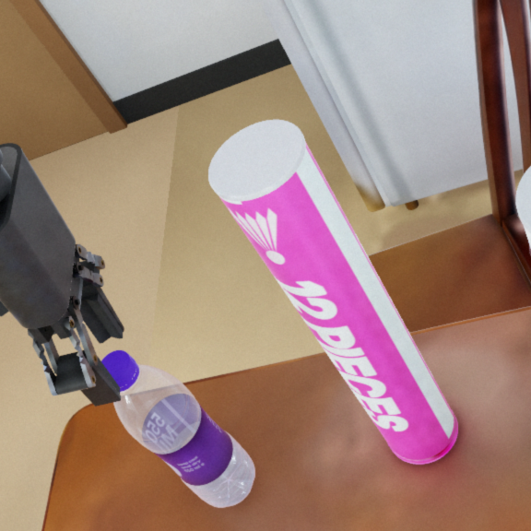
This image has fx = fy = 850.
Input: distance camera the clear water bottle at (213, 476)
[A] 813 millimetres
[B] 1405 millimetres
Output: A
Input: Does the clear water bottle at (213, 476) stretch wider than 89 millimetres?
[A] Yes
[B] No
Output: B
